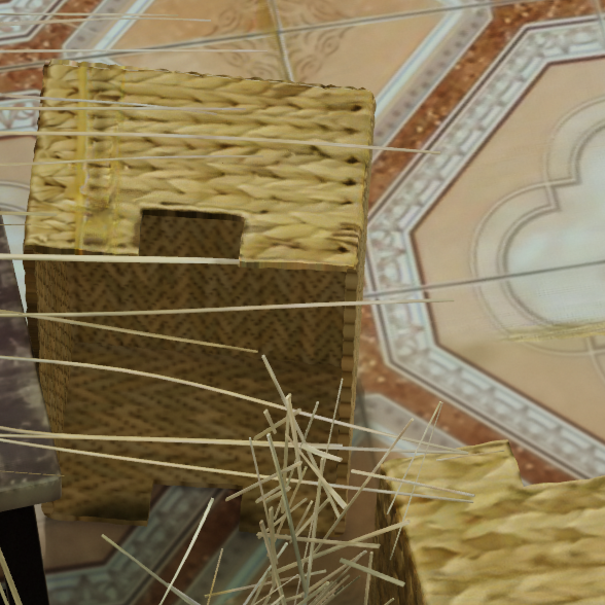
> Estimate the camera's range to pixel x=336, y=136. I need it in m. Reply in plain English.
It's 2.58 metres away.
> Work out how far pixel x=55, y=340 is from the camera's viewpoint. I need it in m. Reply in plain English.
Approximately 2.79 metres.
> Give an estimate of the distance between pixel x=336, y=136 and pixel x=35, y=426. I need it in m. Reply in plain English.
About 0.32 metres.
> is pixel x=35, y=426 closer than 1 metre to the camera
No
